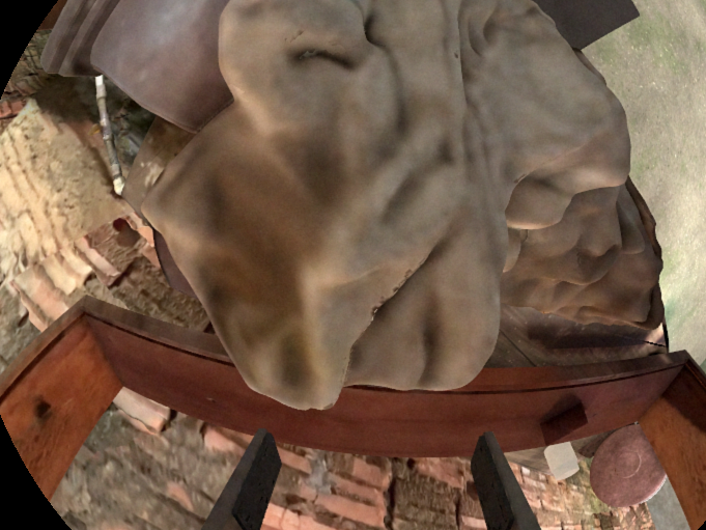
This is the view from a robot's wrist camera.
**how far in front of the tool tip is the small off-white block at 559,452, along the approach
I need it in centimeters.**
13.6 centimetres

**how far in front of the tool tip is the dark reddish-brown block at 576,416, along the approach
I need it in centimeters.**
7.7 centimetres

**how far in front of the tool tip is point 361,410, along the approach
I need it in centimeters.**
7.9 centimetres

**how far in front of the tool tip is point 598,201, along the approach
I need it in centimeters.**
3.9 centimetres

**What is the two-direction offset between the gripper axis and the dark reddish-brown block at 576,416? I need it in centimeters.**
18.2 centimetres right / 7.9 centimetres down

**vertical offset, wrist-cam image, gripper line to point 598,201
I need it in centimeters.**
10.9 centimetres up

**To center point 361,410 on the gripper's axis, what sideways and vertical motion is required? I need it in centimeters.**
1.3 centimetres left / 4.4 centimetres down

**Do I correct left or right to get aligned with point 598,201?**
right

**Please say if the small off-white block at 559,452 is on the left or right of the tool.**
right

